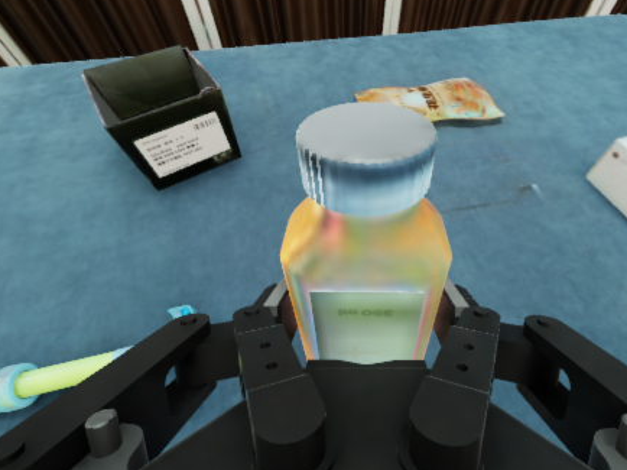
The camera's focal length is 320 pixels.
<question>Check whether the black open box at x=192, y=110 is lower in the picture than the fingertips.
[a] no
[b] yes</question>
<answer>a</answer>
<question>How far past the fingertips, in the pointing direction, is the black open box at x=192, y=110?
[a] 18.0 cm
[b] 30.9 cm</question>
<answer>a</answer>
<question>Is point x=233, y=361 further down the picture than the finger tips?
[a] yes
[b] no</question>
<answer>a</answer>
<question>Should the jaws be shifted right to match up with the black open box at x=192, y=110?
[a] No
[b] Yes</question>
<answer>a</answer>
